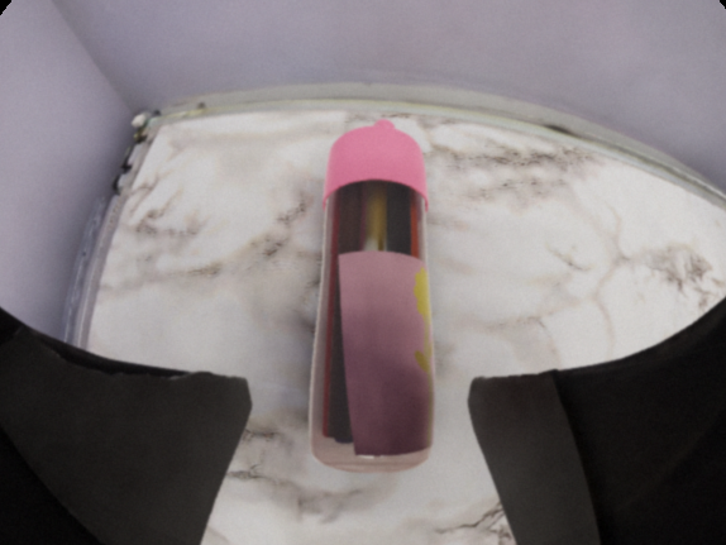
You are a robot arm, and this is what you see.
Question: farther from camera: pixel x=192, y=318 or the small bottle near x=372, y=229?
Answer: pixel x=192, y=318

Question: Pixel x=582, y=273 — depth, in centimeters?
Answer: 13.7 centimeters

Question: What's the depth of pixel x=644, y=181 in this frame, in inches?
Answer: 6.3 inches

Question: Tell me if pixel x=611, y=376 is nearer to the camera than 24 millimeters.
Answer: no

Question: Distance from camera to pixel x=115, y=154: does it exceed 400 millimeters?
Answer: no

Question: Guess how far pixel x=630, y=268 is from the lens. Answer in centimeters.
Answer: 13.7 centimeters

